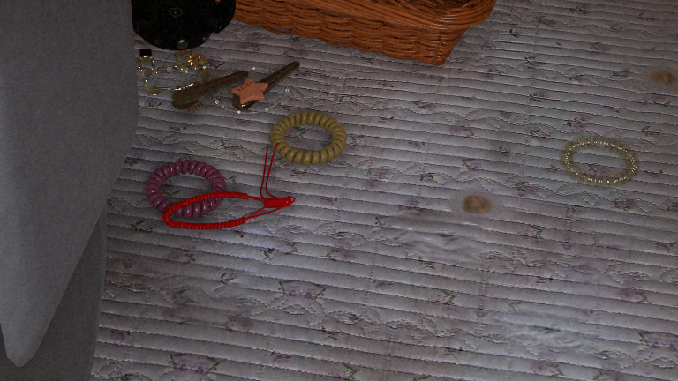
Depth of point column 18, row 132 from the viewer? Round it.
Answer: Looks like 30 centimetres.
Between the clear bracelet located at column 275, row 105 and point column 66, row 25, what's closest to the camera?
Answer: point column 66, row 25
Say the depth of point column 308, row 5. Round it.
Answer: Point column 308, row 5 sits about 96 centimetres away.
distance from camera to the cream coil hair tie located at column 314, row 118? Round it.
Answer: Estimated at 94 centimetres.
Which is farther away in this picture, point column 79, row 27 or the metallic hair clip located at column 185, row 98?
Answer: The metallic hair clip located at column 185, row 98, it's more distant.
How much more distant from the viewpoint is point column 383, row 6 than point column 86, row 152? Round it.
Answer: Looks like 60 centimetres.
